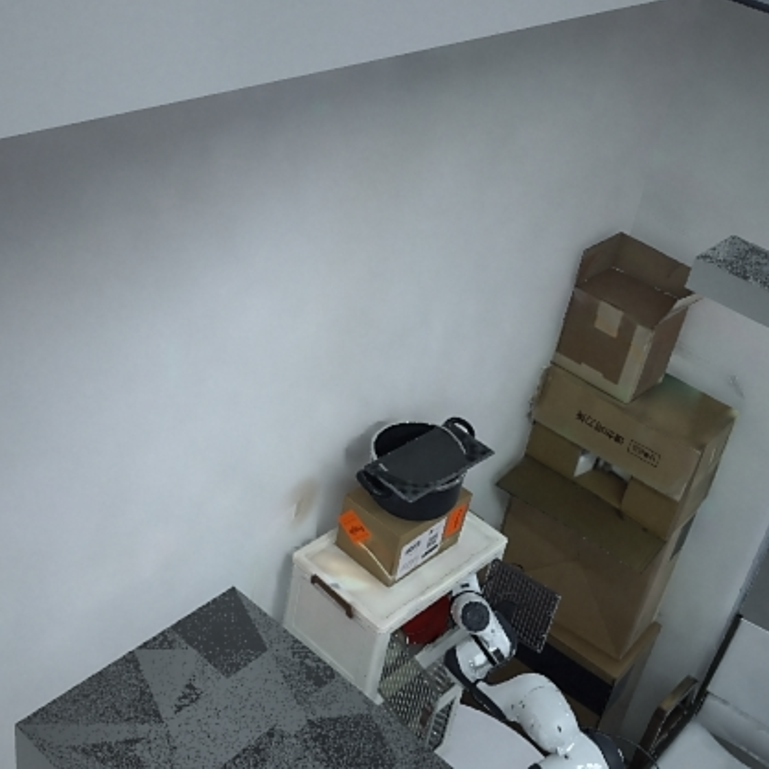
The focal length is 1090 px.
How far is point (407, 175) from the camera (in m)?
2.289
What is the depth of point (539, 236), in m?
2.920
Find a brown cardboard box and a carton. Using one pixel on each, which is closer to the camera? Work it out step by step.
Brown cardboard box: pixel (376, 550), depth ≈ 253.0 cm
Carton: pixel (619, 322), depth ≈ 313.5 cm
Depths: 253.0 < 313.5
Answer: brown cardboard box
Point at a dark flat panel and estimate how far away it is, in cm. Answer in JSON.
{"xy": [431, 460], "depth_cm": 252.6}
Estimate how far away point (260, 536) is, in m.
2.484
